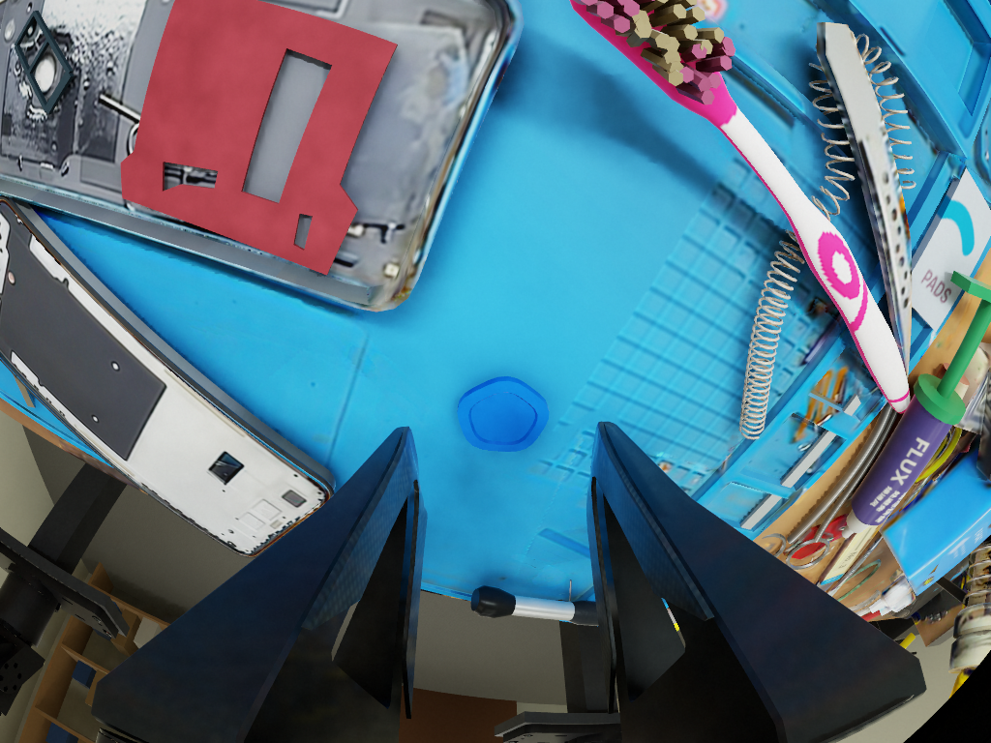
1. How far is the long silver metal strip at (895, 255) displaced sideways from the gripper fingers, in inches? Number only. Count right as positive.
+5
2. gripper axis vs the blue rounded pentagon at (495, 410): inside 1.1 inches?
yes
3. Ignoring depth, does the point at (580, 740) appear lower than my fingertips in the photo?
yes
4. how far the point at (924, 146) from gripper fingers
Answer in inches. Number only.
6
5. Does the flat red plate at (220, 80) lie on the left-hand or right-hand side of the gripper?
left
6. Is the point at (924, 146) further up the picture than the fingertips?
yes
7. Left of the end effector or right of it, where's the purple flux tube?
right
